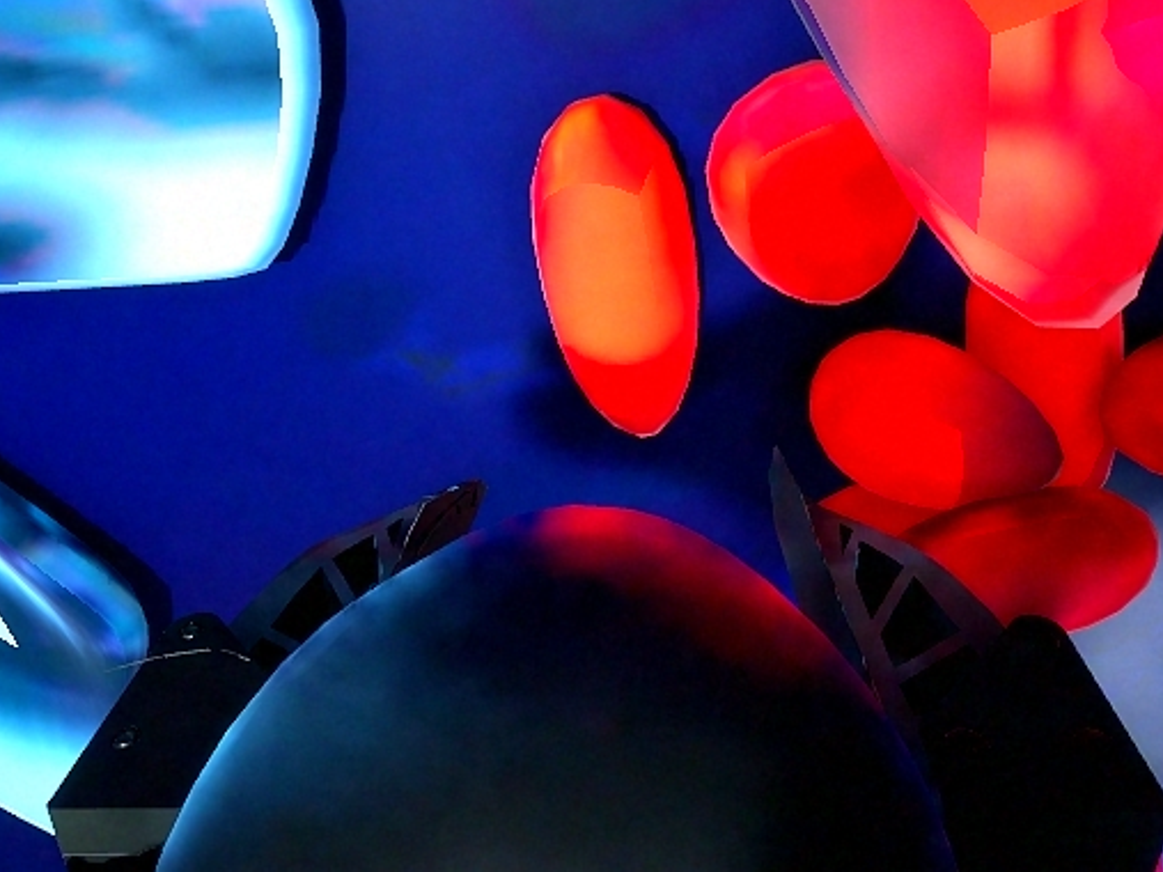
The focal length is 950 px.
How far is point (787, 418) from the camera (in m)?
0.306
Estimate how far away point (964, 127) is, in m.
0.187
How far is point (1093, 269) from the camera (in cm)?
20.5
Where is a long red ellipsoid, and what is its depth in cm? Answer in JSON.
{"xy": [648, 315], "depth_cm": 25.2}
